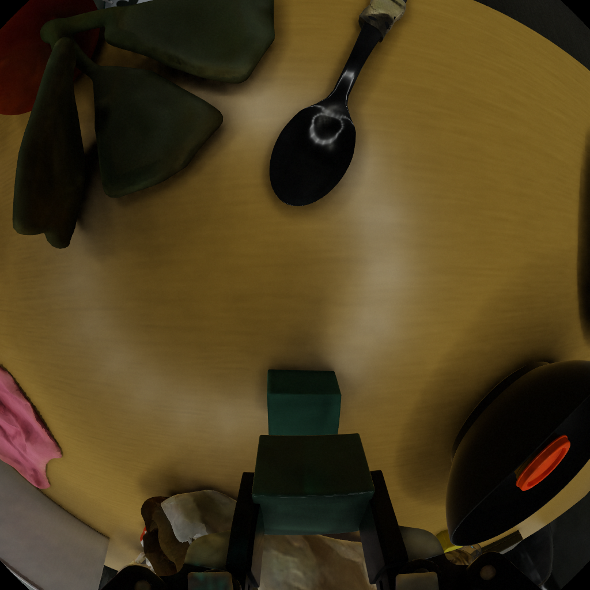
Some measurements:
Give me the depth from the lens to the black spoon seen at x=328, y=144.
11 cm.
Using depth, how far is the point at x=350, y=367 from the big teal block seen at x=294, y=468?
7 cm.
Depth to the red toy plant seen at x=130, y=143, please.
9 cm.
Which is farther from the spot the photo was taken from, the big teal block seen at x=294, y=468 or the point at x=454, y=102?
The point at x=454, y=102.
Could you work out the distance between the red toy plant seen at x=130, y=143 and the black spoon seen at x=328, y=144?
9 cm.
